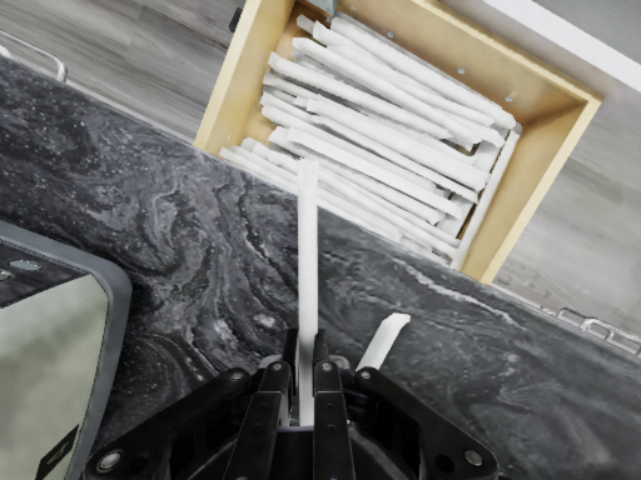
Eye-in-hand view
> distance the wrapped straw at (311, 304) and the point at (158, 135)
A) 257 millimetres B) 164 millimetres C) 67 millimetres D) 105 millimetres
B
> Guess how far the wrapped straw at (311, 304) is from the lens.
A) 33 millimetres B) 15 millimetres C) 72 millimetres D) 155 millimetres
D
> I'm trying to tell which is farther from the camera, the point at (457, 371) or the point at (303, 361).
A) the point at (303, 361) B) the point at (457, 371)
B
> depth of the point at (158, 135)
A) 872 millimetres B) 404 millimetres C) 187 millimetres D) 87 millimetres
C
> Could you estimate how far the point at (71, 220) is from the camera?
A) 467 millimetres B) 304 millimetres C) 197 millimetres
C
